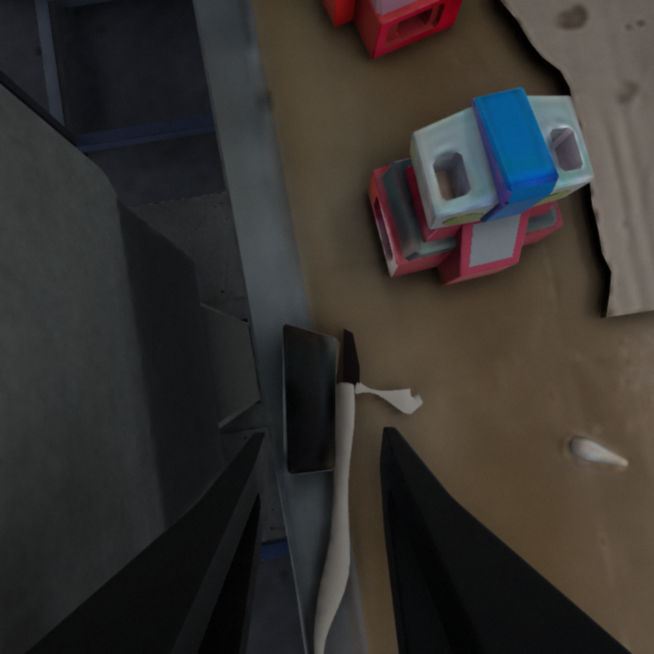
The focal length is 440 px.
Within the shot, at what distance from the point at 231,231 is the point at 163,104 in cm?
46.0

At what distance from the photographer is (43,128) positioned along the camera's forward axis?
151 millimetres

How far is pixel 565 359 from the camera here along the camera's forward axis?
137mm

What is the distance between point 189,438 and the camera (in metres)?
0.25

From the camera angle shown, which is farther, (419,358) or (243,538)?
(419,358)

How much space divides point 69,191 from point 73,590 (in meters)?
0.13

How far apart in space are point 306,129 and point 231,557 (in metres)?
0.12

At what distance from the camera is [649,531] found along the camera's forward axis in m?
0.13

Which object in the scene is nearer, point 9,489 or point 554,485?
point 9,489

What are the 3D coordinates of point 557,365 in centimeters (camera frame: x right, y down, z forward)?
(7.1, 1.2, 13.7)

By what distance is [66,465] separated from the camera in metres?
0.13

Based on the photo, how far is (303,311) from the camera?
137mm

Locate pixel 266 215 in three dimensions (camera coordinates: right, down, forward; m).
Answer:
(-0.019, -0.035, 0.139)

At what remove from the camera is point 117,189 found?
2.931ft

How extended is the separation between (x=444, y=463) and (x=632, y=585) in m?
0.07

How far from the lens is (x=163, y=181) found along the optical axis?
2.937 feet

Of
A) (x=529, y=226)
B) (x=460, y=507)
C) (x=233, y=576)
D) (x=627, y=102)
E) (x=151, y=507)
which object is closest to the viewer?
(x=460, y=507)
